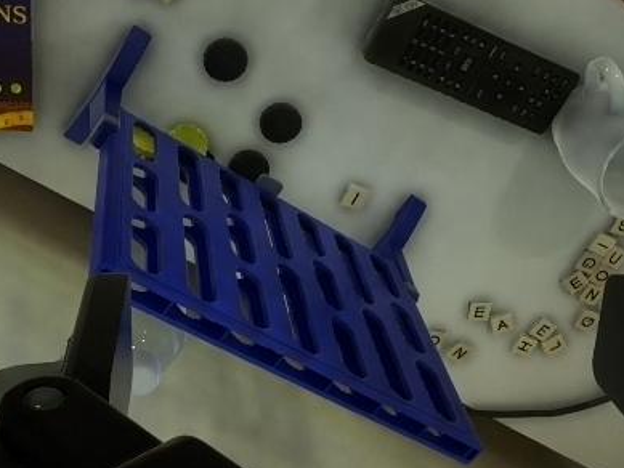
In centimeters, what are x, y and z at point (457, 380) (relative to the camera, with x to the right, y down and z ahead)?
(13.6, 13.7, 84.3)

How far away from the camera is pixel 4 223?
68.8cm

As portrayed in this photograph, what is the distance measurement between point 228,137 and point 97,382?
56.3 cm

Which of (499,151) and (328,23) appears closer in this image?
(328,23)

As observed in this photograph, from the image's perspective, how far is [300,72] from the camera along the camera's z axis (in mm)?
655

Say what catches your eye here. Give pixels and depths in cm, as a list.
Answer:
- black disc [231, 55]: 63.3 cm
- black remote control [443, 53]: 63.8 cm

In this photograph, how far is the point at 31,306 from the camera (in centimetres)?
63.2

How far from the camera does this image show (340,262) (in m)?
0.63

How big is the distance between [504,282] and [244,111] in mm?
288

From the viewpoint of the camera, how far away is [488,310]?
79.8cm

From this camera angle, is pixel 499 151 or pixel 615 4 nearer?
pixel 615 4

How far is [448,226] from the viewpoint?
29.54 inches

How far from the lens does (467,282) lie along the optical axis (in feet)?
2.58

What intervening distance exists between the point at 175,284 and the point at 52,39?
0.25 metres

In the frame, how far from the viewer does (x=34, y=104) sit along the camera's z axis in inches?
24.85

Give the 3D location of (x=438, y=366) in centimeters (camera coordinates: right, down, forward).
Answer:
(8.3, 8.6, 59.0)

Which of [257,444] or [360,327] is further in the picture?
[257,444]

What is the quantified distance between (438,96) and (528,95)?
0.07 metres
